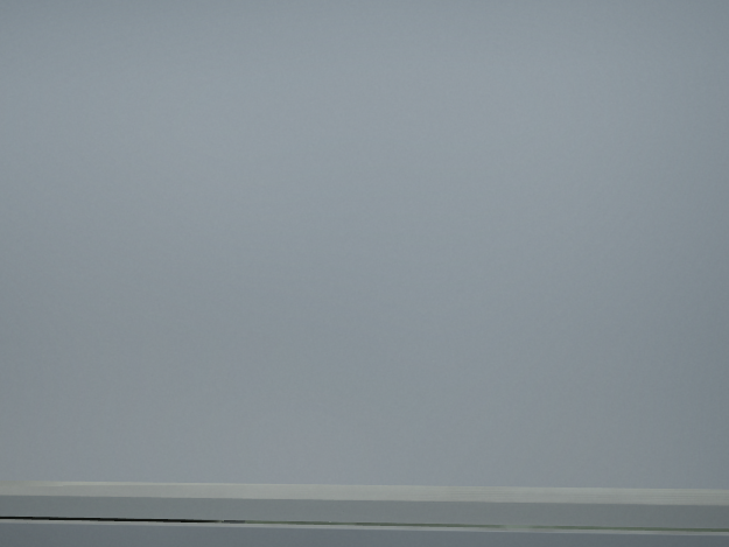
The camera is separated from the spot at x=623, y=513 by 60.0 centimetres.
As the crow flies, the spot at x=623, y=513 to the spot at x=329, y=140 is 20.7 centimetres.
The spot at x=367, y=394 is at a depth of 62.8 centimetres.
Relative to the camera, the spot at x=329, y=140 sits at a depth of 60.8 centimetres.
